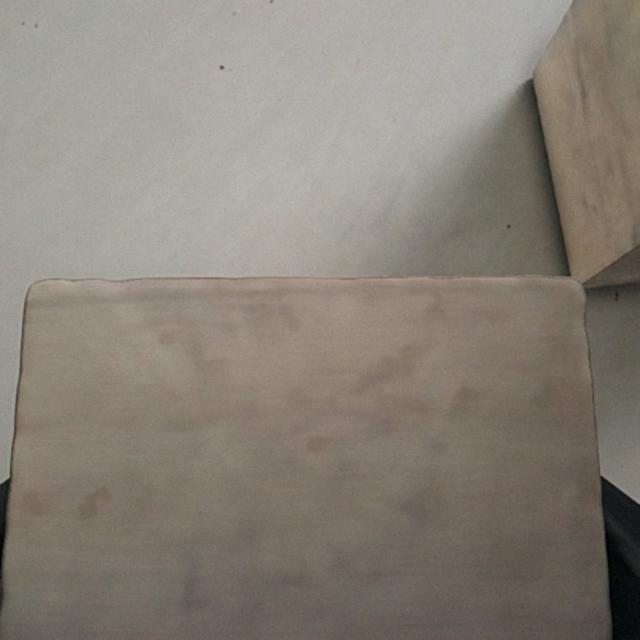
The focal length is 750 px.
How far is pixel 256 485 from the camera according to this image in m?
0.075

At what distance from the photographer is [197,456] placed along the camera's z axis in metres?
0.076

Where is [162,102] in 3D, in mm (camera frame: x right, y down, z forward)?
(-55, -76, 262)

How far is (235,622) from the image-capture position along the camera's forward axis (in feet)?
0.238

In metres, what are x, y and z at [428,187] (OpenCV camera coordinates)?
(0.037, -0.045, 0.257)

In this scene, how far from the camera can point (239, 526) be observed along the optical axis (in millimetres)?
74

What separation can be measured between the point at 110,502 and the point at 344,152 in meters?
0.201

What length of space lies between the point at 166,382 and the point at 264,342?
11mm

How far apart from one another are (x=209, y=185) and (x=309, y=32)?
0.067 m

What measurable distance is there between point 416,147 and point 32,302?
0.200 m

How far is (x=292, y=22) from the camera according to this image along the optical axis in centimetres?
26.9

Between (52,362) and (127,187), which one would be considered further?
(127,187)

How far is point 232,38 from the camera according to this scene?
0.267 m

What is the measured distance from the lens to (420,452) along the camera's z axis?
76 mm

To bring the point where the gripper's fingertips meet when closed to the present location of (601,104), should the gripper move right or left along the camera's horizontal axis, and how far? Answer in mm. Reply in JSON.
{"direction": "right", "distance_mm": 81}

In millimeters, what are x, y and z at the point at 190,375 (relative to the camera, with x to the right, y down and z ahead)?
(-13, 6, 78)

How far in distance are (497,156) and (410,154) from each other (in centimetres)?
3.0

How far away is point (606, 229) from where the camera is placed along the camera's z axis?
219mm

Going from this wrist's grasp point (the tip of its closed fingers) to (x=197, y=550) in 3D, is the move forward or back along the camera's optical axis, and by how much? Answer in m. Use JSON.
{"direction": "back", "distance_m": 0.032}

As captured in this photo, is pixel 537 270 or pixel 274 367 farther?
pixel 537 270

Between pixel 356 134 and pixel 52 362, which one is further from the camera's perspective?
pixel 356 134

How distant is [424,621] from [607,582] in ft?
0.060

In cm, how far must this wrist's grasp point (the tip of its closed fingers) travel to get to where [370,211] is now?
16.3

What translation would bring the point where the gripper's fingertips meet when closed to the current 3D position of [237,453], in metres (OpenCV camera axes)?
(-0.007, -0.014, -0.030)

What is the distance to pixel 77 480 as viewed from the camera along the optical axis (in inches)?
2.97
